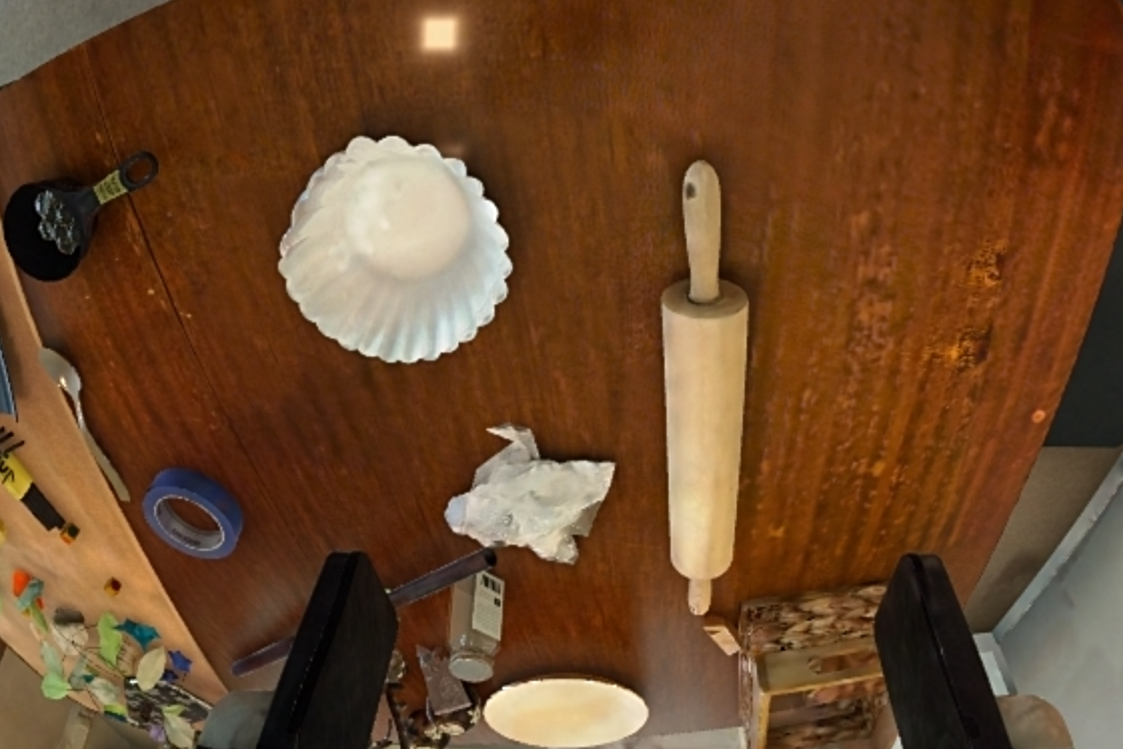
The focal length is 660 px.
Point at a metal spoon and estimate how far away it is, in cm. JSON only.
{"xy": [51, 361], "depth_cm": 42.5}
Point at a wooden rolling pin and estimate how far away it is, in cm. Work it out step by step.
Position in the image: (715, 407)
Opposite edges: (667, 387), (744, 387)
Apparent span = 744 − 667 = 77 px
True span ≈ 5.4 cm
Distance from the camera = focal length × true span ÷ apparent span = 660 × 5.4 ÷ 77 = 46.3 cm
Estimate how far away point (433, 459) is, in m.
0.55
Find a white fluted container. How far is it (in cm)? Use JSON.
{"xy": [435, 243], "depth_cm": 41.6}
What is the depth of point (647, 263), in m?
0.44
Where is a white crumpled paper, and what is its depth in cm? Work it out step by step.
Position in the image: (517, 515)
Opposite edges: (475, 474), (592, 521)
Apparent span = √((592 − 475)² + (521 − 474)²) = 126 px
True span ≈ 11.1 cm
Distance from the camera = focal length × true span ÷ apparent span = 660 × 11.1 ÷ 126 = 58.1 cm
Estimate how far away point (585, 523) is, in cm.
58.7
